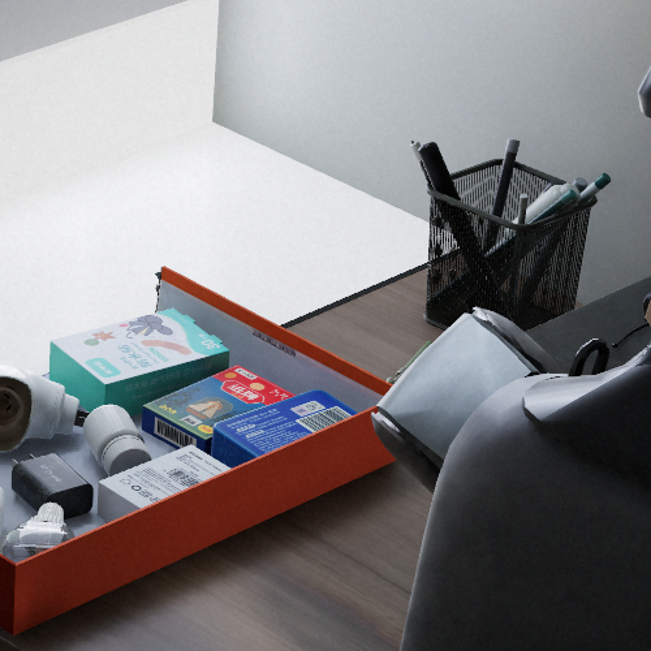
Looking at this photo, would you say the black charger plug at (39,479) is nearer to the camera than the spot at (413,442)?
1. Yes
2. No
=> 2.
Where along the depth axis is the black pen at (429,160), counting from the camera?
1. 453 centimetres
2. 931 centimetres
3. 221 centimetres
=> 3.
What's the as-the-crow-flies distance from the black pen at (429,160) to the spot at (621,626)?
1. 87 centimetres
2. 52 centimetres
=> 1.
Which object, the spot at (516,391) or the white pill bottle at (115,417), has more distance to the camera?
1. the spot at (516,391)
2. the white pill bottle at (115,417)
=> 2.
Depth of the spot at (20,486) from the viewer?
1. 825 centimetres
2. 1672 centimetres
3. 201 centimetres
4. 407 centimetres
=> 3.
